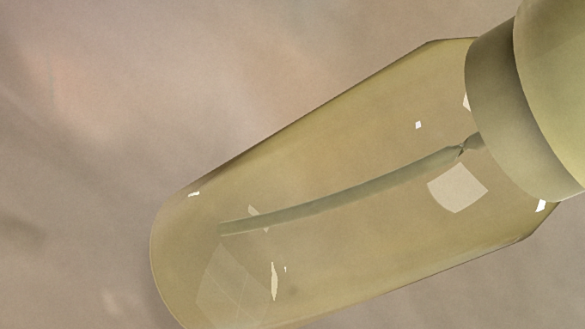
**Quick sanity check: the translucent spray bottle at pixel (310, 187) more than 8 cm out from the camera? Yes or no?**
yes

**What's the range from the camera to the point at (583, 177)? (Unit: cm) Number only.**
11.1

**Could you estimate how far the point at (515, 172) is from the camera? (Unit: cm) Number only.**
12.1

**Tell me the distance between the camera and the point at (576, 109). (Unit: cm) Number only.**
10.7

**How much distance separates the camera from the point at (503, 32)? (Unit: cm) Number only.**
12.2

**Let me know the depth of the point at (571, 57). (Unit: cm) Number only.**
10.6

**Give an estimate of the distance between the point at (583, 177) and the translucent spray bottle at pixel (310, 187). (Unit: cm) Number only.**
4.1

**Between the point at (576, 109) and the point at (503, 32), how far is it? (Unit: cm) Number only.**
1.9

